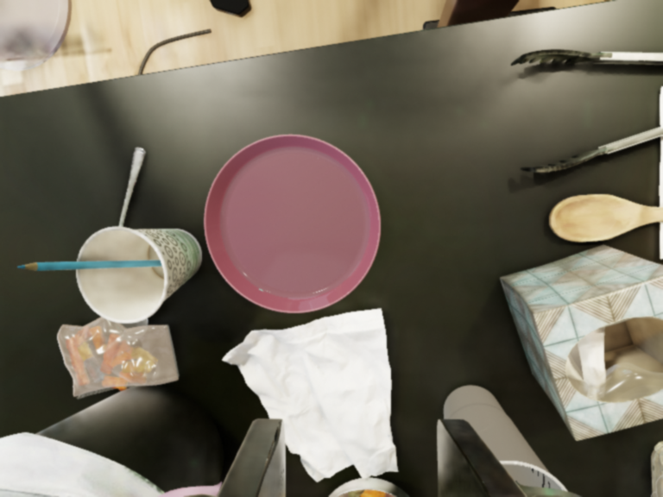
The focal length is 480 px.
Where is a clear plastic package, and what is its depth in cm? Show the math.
Position in the image: (110, 357)
Endpoints: (63, 362), (172, 343)
Apparent size = √((172 − 63)² + (362 − 343)²) = 111 px
Real size ≈ 12.9 cm
Depth = focal length × real size / apparent size = 480 × 12.9 / 111 = 55.8 cm
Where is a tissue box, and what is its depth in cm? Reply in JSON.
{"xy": [616, 288], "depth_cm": 37.0}
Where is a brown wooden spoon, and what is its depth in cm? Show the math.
Position in the image: (605, 214)
Endpoints: (606, 194), (606, 239)
Apparent size = 239 − 194 = 45 px
Real size ≈ 4.5 cm
Depth = focal length × real size / apparent size = 480 × 4.5 / 45 = 48.0 cm
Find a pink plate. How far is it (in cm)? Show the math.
Position in the image: (276, 230)
Endpoints: (292, 134), (292, 313)
Apparent size = 313 − 134 = 179 px
Real size ≈ 18.9 cm
Depth = focal length × real size / apparent size = 480 × 18.9 / 179 = 50.7 cm
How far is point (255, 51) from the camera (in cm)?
121.2
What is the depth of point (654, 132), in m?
0.448
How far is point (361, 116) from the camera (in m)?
0.498
